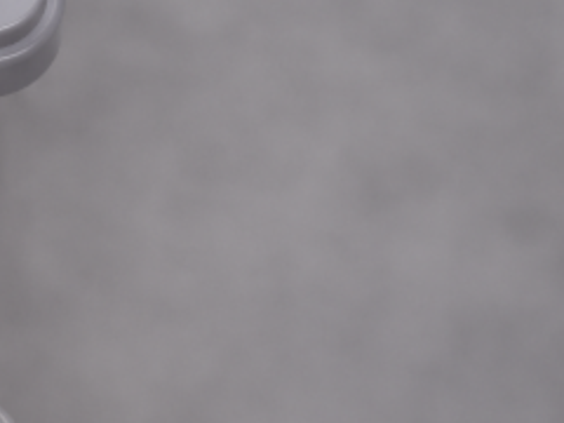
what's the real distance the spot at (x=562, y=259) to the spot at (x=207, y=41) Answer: 12.5 cm.
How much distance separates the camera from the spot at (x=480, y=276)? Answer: 110.2 cm.
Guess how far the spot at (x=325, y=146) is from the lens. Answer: 111.9 cm.
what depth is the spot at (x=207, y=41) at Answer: 113.4 cm.
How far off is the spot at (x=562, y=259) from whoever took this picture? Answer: 110.7 cm.
